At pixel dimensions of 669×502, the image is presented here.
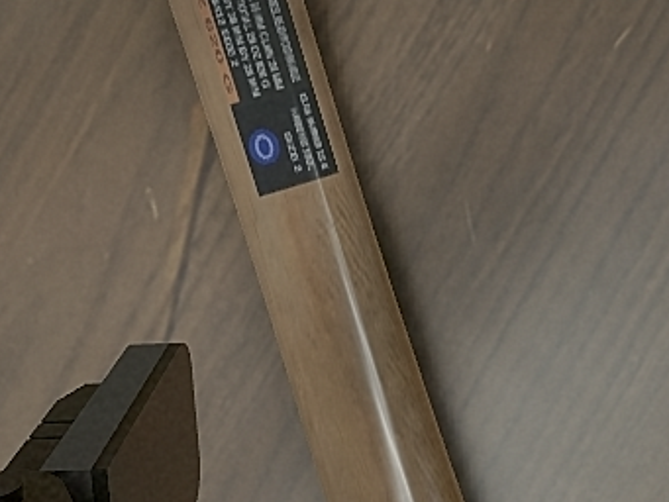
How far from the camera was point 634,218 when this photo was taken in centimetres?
31.6

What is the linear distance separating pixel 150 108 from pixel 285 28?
0.055 m

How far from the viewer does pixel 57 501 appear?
11.1 cm

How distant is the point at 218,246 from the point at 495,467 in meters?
0.099

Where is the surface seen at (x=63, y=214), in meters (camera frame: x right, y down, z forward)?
(-0.075, -0.011, 0.341)

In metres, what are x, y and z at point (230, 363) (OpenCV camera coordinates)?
(-0.029, 0.031, 0.339)

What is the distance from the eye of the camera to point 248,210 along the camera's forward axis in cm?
30.6

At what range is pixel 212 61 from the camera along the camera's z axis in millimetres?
301

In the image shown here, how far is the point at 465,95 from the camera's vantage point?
12.55 inches

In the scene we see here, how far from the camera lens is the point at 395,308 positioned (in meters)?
0.312

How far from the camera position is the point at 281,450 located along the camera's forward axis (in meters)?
0.340

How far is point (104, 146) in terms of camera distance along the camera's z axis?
0.336 meters

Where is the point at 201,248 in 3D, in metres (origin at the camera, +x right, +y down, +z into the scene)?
(-0.037, -0.001, 0.336)

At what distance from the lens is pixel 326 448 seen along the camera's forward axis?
1.020ft
